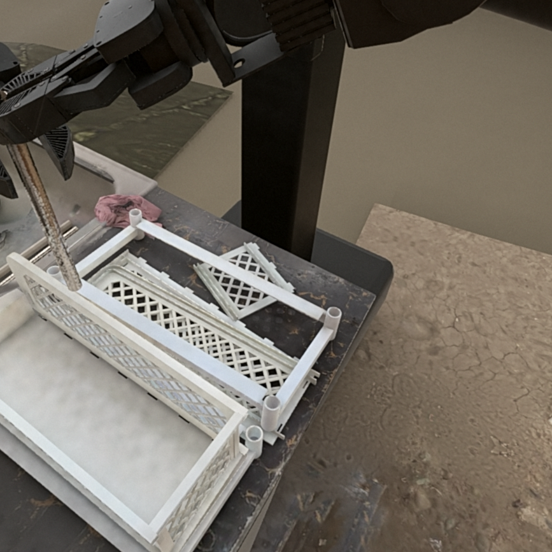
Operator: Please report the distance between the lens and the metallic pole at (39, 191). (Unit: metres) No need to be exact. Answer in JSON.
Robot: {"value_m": 0.4}
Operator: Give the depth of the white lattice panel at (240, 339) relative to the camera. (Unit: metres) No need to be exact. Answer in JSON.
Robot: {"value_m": 0.7}
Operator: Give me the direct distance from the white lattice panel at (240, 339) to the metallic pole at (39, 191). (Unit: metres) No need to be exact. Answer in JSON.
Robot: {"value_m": 0.4}
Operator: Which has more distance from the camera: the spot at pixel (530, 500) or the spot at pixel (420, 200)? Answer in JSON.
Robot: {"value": "spot at pixel (420, 200)"}
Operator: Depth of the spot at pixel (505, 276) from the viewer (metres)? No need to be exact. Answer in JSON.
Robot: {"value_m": 1.8}
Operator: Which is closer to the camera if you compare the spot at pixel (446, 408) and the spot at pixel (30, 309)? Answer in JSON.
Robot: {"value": "spot at pixel (30, 309)"}
